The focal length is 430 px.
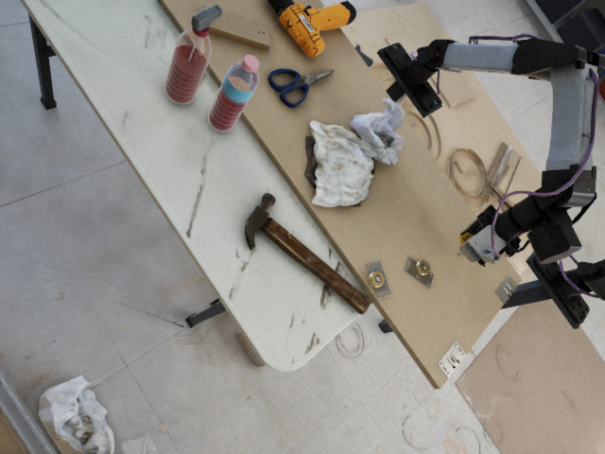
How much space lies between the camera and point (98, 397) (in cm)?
123.9

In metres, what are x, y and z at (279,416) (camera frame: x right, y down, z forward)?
(-0.077, 0.634, 1.447)

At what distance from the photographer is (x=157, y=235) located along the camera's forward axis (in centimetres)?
146.8

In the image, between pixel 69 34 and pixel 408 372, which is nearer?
pixel 69 34

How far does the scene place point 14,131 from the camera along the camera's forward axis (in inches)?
54.25

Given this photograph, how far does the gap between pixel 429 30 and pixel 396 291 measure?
2147mm

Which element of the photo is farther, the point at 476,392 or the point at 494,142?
the point at 494,142

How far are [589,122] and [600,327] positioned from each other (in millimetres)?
2129

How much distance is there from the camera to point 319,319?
2.615ft

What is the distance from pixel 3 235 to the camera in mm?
1269

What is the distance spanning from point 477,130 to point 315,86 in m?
1.725

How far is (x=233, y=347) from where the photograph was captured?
1.455 meters

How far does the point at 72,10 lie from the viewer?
2.575 ft

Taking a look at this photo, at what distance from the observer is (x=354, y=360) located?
1640mm

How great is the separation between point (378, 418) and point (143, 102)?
1.369 m

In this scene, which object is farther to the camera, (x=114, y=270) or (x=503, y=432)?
(x=503, y=432)

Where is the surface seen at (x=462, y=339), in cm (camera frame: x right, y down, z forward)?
(33.7, 23.6, 91.0)
